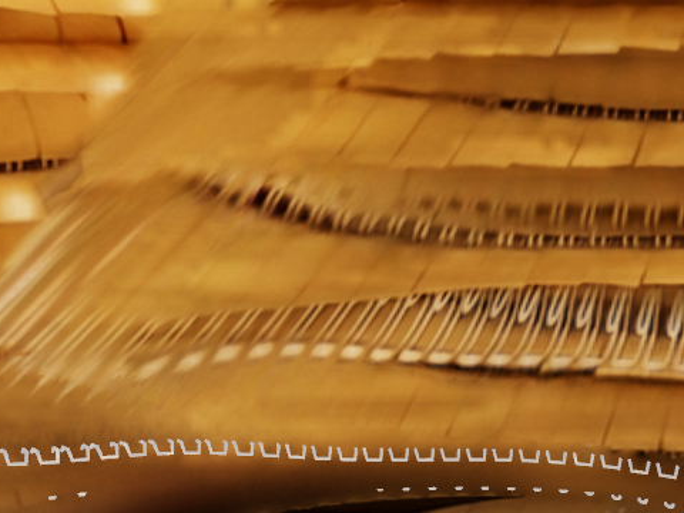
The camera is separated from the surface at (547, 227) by 285mm.
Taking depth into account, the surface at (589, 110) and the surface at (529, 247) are 43mm apart.
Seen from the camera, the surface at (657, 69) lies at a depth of 276mm.
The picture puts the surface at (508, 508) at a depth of 322mm.
